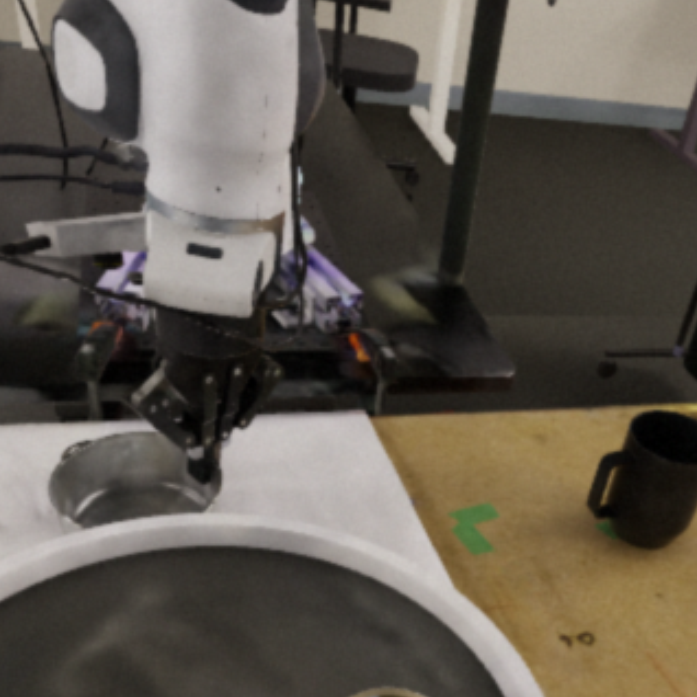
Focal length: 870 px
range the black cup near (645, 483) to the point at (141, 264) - 59.7 cm
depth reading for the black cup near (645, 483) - 69.6 cm
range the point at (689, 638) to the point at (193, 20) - 54.6 cm
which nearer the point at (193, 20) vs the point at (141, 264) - The point at (193, 20)
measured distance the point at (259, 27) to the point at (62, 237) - 19.5 cm
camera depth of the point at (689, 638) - 64.1 cm
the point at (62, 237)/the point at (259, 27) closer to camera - The point at (259, 27)
